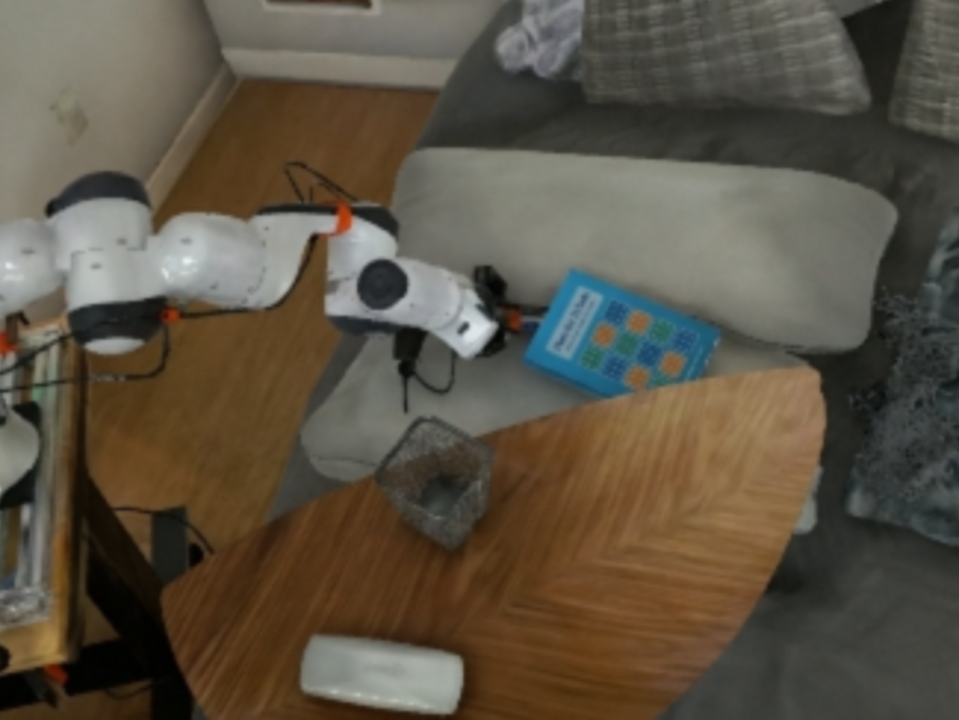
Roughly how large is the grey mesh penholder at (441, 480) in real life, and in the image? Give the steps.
Physical span ~ 12.3 cm
Edge pixels: (395, 445), (485, 513)
Apparent span = sqrt((485 - 395)**2 + (513 - 445)**2) = 113 px
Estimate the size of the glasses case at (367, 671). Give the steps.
Physical span ~ 16.6 cm
Edge pixels: (301, 662), (463, 685)
Apparent span = sqrt((463 - 301)**2 + (685 - 662)**2) = 164 px
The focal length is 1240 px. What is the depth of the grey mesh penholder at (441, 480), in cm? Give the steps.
Depth = focal length * physical span / apparent span = 1240 * 12.3 / 113 = 135.0 cm
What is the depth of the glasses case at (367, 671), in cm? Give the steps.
Depth = focal length * physical span / apparent span = 1240 * 16.6 / 164 = 125.5 cm
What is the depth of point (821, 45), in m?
2.109
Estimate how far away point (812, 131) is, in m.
2.293
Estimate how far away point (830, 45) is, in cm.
210.7
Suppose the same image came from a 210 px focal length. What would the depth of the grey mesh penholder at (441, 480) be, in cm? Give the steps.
Depth = focal length * physical span / apparent span = 210 * 12.3 / 113 = 22.9 cm
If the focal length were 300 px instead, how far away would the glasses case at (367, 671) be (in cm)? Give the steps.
Depth = focal length * physical span / apparent span = 300 * 16.6 / 164 = 30.4 cm
